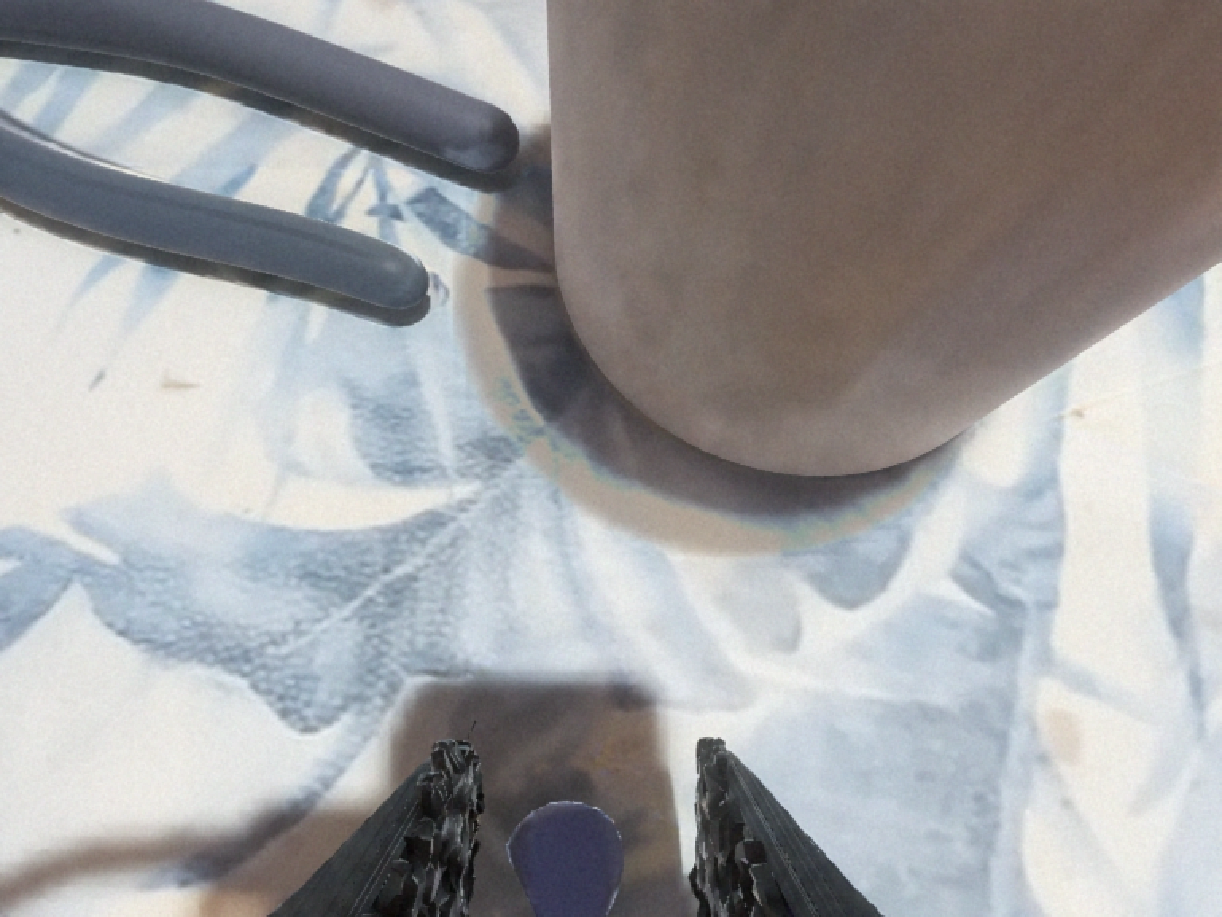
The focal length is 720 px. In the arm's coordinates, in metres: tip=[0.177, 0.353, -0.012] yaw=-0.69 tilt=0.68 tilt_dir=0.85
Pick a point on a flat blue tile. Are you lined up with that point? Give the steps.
Flat blue tile: pixel (570, 857)
Spot straight below the gripper: (581, 760)
Error right in the image: about -0.002 m
Error up in the image: about -0.013 m
Image right, in the arm's axes = (cos(yaw), sin(yaw)) = (cos(-0.69), sin(-0.69)) = (0.771, -0.637)
Image up, in the arm's axes = (-sin(yaw), cos(yaw)) = (0.637, 0.771)
Move = error right * image right + error up * image up = -0.002 * (0.771, -0.637) + (-0.013) * (0.637, 0.771) = (-0.010, -0.009) m
Goal = tip + move = (0.177, 0.353) + (-0.010, -0.009) = (0.167, 0.344) m
Distance to move = sqrt((-0.010)^2 + (-0.009)^2) = 0.013 m
Lined up (within 0.02 m)? 0.013 < 0.02, so yes
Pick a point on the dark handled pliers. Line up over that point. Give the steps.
Dark handled pliers: pixel (427, 112)
Spot straight below the gripper: (581, 760)
Error right in the image: about -0.035 m
Error up in the image: about 0.121 m
Image right, in the arm's axes = (cos(yaw), sin(yaw)) = (cos(-0.69), sin(-0.69)) = (0.771, -0.637)
Image up, in the arm's axes = (-sin(yaw), cos(yaw)) = (0.637, 0.771)
Move = error right * image right + error up * image up = -0.035 * (0.771, -0.637) + 0.121 * (0.637, 0.771) = (0.050, 0.116) m
Goal = tip + move = (0.177, 0.353) + (0.050, 0.116) = (0.227, 0.469) m
Distance to move = sqrt(0.050^2 + 0.116^2) = 0.126 m
Lined up to begin with (within 0.02 m)? 0.126 >= 0.02, so no
